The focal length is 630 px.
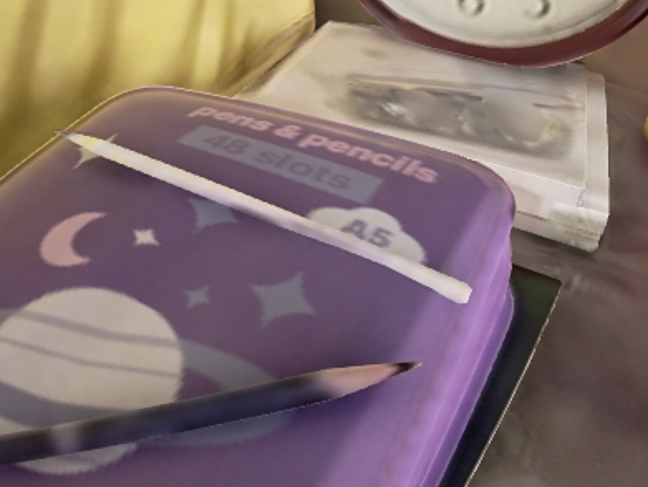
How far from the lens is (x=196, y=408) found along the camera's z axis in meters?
0.13

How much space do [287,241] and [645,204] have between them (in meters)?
0.25

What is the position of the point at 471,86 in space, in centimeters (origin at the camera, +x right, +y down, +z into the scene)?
(8.8, -9.5, 36.4)

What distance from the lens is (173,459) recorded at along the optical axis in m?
0.13

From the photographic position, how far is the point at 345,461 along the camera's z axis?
130 mm

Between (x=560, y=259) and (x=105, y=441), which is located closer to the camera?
(x=105, y=441)

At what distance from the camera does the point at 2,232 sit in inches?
7.13

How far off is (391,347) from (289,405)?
33mm

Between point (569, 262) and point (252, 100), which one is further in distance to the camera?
point (252, 100)

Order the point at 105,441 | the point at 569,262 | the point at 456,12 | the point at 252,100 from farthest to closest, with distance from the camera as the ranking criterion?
the point at 456,12 > the point at 252,100 > the point at 569,262 > the point at 105,441

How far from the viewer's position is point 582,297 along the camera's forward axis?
0.902 ft

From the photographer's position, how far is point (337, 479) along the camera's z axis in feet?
0.42

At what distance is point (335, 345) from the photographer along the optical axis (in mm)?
151

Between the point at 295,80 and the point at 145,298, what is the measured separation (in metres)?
0.24

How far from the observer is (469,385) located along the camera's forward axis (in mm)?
187

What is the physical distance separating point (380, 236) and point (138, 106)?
0.393 feet

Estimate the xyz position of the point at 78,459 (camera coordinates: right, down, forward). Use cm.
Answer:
(-5.4, 4.7, 12.5)
